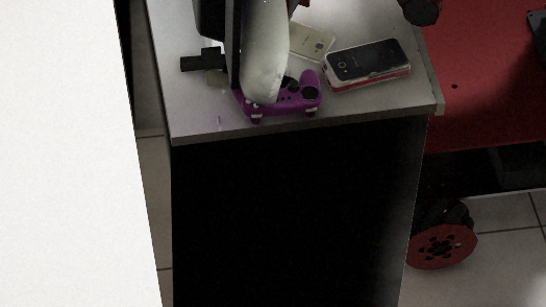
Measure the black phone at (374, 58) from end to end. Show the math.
True span ≈ 14.5 cm
Edge pixels: (329, 69), (404, 51)
Span in pixels = √((404 − 329)² + (69 − 51)²) = 77 px
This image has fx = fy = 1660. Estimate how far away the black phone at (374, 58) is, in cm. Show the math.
Depth = focal length × true span ÷ span in pixels = 1660 × 14.5 ÷ 77 = 312.6 cm
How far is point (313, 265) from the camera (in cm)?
332.6
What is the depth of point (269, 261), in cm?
329.1
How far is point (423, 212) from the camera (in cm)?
370.5
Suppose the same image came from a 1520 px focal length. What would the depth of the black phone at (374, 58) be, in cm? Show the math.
Depth = focal length × true span ÷ span in pixels = 1520 × 14.5 ÷ 77 = 286.2 cm
